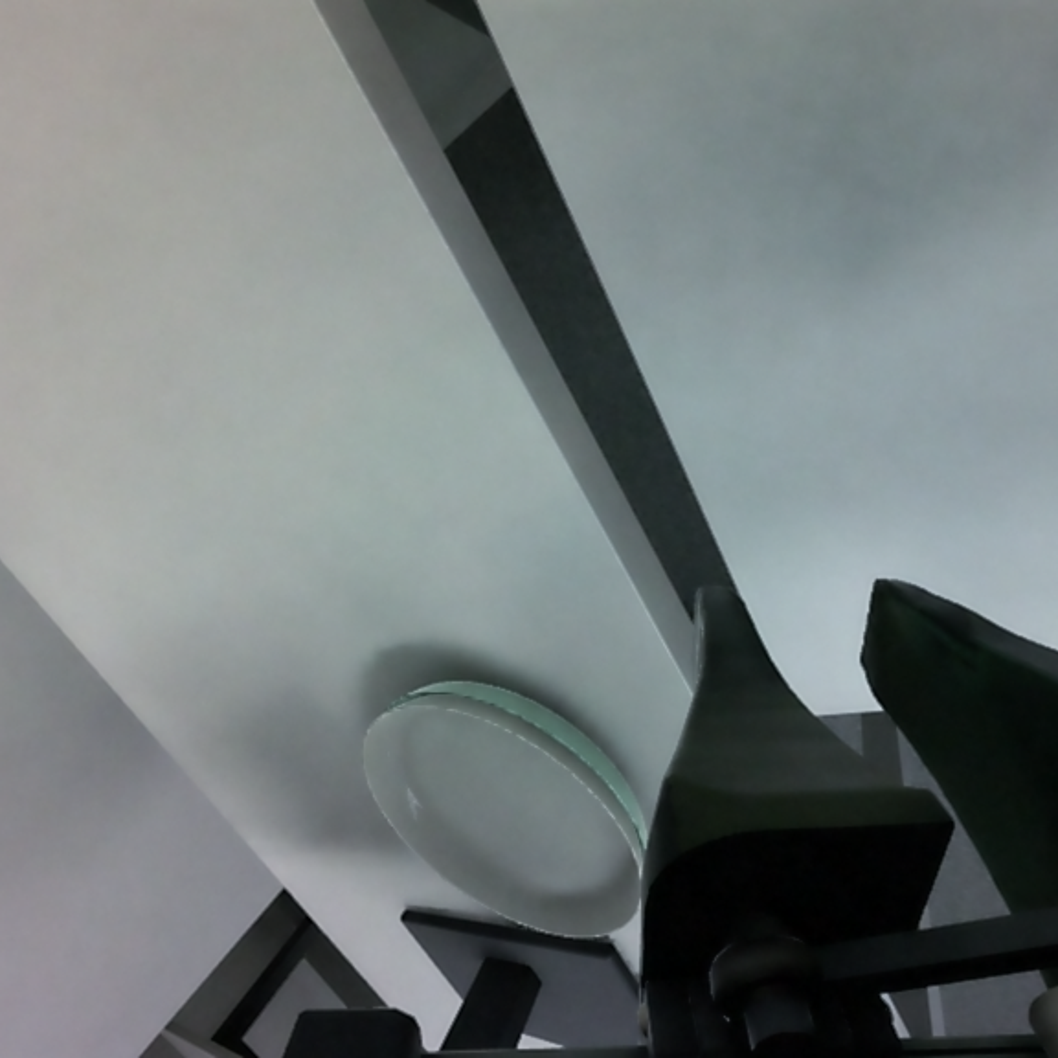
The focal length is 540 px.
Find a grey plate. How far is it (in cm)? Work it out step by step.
Location: (526, 803)
Opposite edges: (378, 718), (637, 912)
Size in the image = sqrt((637 - 378)**2 + (912 - 718)**2) = 324 px
True size ~ 18.6 cm
Distance from the camera = focal length * true size / size in the image = 540 * 18.6 / 324 = 31.0 cm
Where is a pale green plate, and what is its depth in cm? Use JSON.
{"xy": [575, 737], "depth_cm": 27.7}
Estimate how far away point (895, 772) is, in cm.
74.6
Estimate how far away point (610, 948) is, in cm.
37.5
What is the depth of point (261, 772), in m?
0.490
